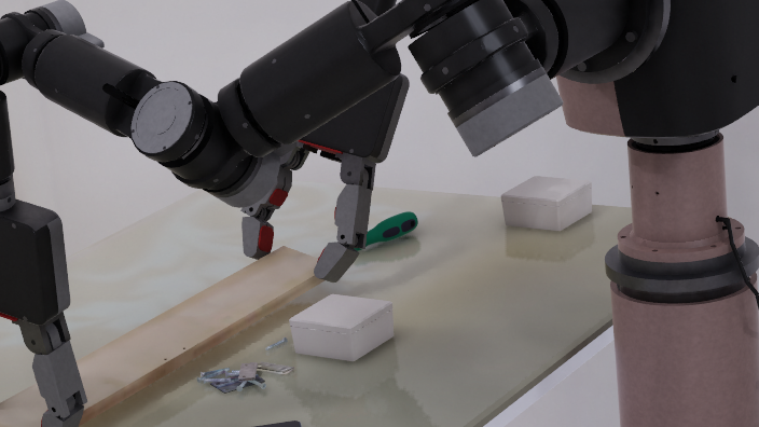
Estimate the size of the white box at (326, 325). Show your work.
Actual span: about 12.3 cm
Opposite edges: (289, 321), (393, 334)
Span in the image = sqrt((393 - 289)^2 + (334 - 321)^2) = 105 px
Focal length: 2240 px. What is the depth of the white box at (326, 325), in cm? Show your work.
Distance from the camera = focal length * actual span / span in the image = 2240 * 12.3 / 105 = 262.4 cm
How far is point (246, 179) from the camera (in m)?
2.075
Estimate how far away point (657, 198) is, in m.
2.328
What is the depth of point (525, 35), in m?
1.956
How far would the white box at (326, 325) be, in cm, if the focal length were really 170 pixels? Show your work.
Distance from the camera = focal length * actual span / span in the image = 170 * 12.3 / 105 = 19.9 cm
